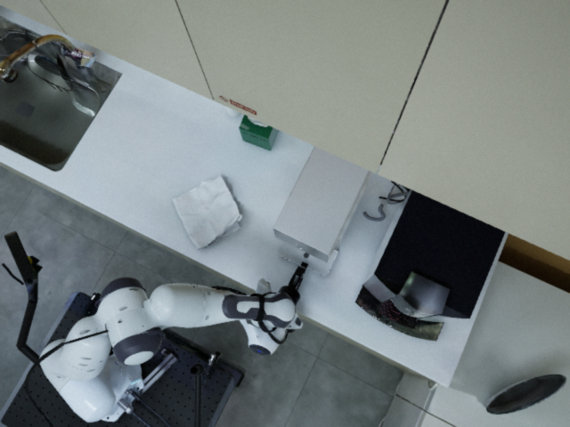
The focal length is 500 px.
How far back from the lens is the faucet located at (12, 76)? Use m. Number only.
1.73
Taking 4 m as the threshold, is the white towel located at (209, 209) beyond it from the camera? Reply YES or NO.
NO.
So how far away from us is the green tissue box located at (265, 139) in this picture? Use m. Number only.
1.75
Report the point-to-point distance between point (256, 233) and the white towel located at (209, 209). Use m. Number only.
0.19
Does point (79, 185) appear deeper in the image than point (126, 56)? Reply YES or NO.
YES.
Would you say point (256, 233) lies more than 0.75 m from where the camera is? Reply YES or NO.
YES.
